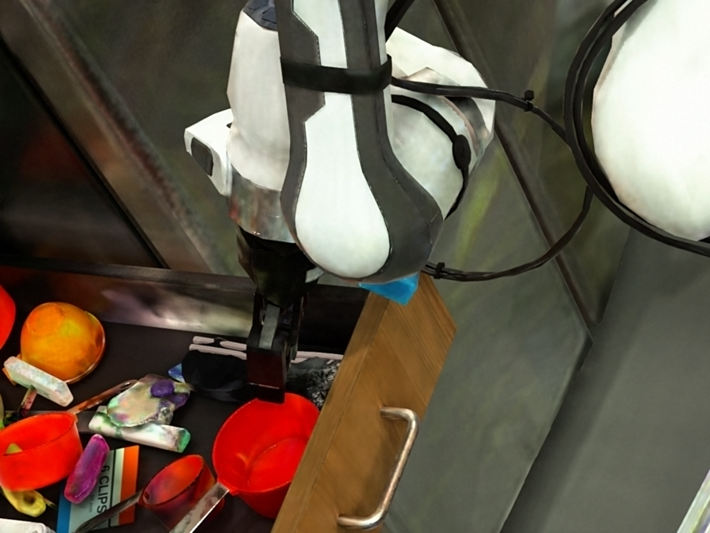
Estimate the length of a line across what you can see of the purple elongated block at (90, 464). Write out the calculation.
Real size ≈ 5.7 cm
Endpoints: (70, 501), (105, 440)
Size in the image = sqrt((105 - 70)^2 + (501 - 440)^2) = 70 px
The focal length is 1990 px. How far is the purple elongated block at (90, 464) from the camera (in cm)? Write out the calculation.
Distance from the camera = focal length * real size / size in the image = 1990 * 5.7 / 70 = 162.0 cm
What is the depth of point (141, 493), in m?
1.545
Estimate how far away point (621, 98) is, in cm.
95.4
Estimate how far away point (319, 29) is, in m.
1.161
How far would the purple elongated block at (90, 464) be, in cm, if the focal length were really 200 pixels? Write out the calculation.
Distance from the camera = focal length * real size / size in the image = 200 * 5.7 / 70 = 16.3 cm
